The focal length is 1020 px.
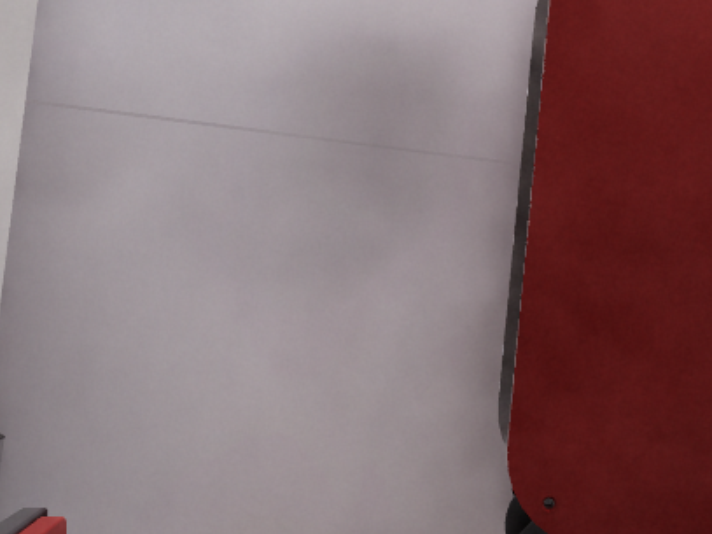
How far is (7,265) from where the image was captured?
47.54 inches

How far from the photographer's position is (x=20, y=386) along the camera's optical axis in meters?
1.215

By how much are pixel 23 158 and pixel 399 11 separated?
18.04 inches

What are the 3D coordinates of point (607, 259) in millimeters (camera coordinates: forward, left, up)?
(814, -204, 5)

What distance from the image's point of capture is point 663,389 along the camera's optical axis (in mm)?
816

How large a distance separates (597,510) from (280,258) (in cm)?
49.4

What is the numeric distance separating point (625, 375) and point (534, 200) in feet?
0.525

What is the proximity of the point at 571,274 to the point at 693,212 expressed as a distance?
11.1 centimetres

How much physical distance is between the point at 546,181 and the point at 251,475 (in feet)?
1.831

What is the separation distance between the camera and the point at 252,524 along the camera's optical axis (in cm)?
119.9

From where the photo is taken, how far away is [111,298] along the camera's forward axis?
3.932 ft

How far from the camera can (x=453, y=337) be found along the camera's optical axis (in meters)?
1.163

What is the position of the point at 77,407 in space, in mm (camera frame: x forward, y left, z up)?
(1210, 313, -158)

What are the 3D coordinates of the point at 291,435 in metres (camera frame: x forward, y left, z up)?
(1.188, 0.072, -0.190)

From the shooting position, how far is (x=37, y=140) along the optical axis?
1.196 m

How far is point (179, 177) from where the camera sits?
1183 millimetres

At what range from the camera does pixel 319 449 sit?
1.186 metres

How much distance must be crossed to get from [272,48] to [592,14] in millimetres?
461
